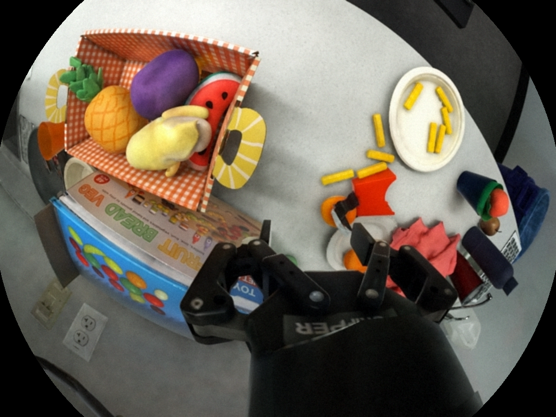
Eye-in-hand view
I want to know how far the red holder at pixel (x=372, y=189) is from the camera. (Unit: cm)
Answer: Somewhere near 27.5 centimetres.
I want to know how far the purple oval toy at pixel (x=178, y=69) is from the camera. (Unit: cm)
Answer: Somewhere near 14.3 centimetres.
I want to know how far the yellow banana plushie at pixel (x=183, y=127) is from the camera. (Unit: cm)
Answer: Somewhere near 15.7 centimetres.
